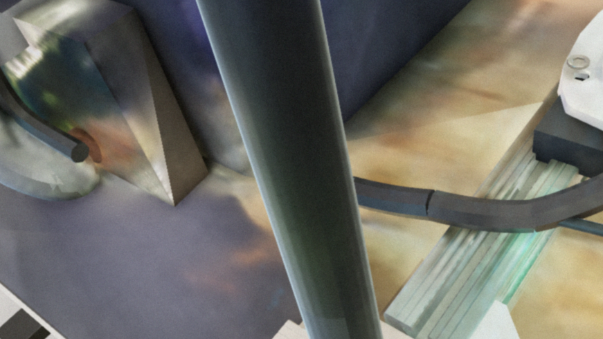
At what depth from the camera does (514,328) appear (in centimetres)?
28.9

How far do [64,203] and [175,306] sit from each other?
5.21 inches

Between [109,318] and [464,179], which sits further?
[464,179]

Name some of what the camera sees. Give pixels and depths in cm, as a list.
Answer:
- thick cord (406, 206): 33.1 cm

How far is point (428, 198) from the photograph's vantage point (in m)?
0.33

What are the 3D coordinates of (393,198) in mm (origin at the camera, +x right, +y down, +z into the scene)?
(47, 15, 336)

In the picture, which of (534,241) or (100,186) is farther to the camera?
(100,186)

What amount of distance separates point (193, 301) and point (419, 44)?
0.847 ft

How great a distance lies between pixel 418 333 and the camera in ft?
1.00

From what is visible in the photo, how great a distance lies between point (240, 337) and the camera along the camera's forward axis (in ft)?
1.15

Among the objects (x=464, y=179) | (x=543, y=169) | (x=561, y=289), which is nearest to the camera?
(x=561, y=289)

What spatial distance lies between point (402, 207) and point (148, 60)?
0.16 metres

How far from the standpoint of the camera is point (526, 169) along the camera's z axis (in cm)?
35.0

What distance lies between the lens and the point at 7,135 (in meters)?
0.37

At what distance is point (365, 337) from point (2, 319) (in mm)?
1415

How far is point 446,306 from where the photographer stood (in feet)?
1.02

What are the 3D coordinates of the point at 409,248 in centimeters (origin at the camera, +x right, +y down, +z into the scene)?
(6.1, 4.5, 37.3)

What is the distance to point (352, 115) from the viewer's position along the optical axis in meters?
0.46
